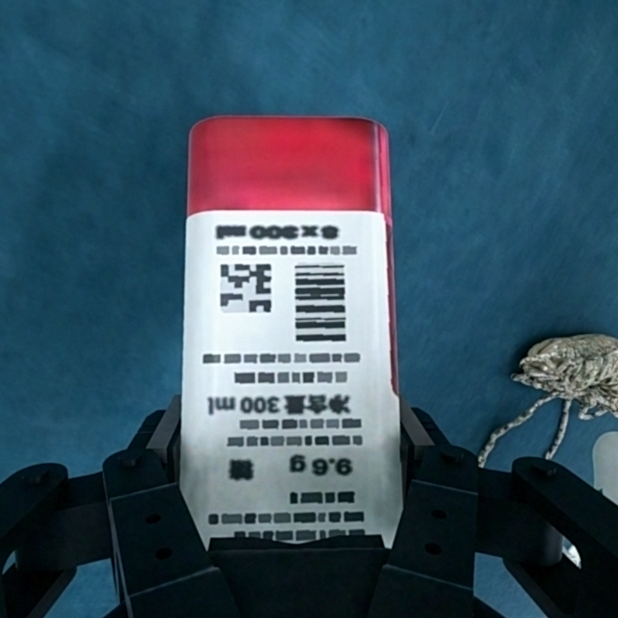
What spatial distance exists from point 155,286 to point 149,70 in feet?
0.30

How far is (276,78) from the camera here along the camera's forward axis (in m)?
0.21

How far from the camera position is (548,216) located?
0.34 metres

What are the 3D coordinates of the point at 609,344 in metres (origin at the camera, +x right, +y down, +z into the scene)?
(0.232, 0.027, 0.381)

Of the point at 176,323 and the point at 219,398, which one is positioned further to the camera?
the point at 176,323

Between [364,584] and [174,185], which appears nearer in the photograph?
[364,584]

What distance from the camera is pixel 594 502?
9.6 cm

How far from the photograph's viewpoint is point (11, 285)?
19.7 cm

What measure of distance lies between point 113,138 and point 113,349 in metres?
0.10

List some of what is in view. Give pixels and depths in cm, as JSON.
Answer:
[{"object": "coiled rope", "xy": [602, 370], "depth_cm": 37.6}]

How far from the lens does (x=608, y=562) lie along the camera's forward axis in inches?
3.29

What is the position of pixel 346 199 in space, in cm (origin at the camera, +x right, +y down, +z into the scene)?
(1.0, -2.9, 12.6)

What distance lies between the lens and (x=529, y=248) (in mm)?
340

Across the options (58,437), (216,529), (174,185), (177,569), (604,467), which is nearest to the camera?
(177,569)

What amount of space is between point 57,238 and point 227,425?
0.13 metres

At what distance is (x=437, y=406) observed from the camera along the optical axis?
0.37 meters

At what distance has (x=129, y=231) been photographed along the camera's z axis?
0.689 ft

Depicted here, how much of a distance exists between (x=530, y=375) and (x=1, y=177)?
353mm
